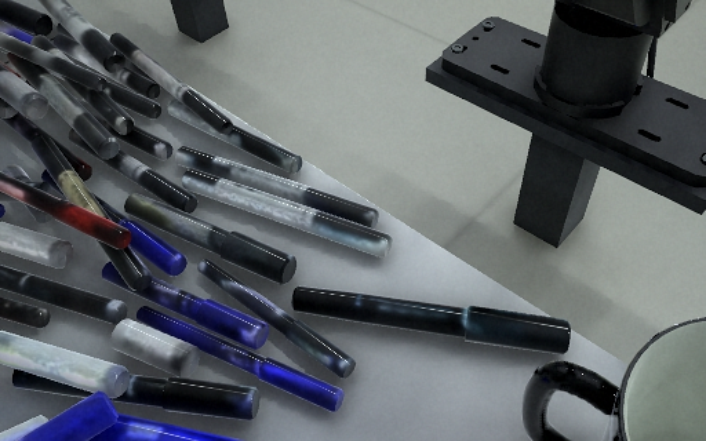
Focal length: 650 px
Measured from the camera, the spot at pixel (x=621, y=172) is 41.3 centimetres away.
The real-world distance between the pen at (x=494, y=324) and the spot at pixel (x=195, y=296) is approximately 15.3 centimetres.
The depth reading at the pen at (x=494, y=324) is 31.5 centimetres.
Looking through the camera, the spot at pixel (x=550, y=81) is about 42.3 centimetres away.
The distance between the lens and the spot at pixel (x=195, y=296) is 34.0 centimetres.
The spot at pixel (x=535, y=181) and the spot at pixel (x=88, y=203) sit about 31.8 centimetres from each other.
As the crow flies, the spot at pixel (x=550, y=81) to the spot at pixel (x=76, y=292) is 31.4 centimetres.
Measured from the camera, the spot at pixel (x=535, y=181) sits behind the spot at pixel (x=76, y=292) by 15.3 centimetres.
